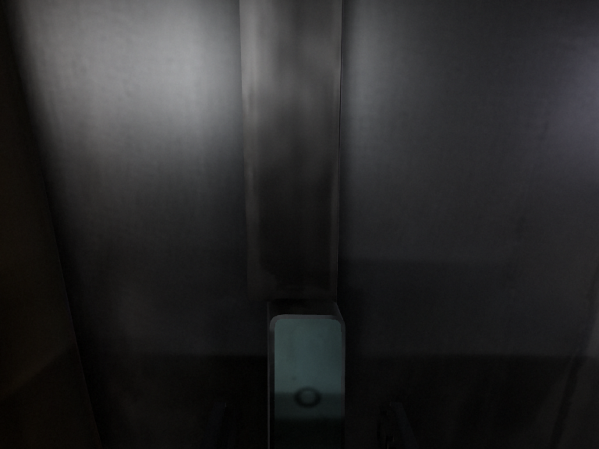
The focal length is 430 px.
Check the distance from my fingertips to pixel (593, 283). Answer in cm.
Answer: 10.2 cm
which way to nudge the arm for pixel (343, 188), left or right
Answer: Right
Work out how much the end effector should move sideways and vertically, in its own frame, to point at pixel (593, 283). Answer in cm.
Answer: 9.2 cm right, then 4.0 cm up
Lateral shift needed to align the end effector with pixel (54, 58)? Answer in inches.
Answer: 2.7 in left
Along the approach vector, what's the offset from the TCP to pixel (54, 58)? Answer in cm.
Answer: 1.6 cm
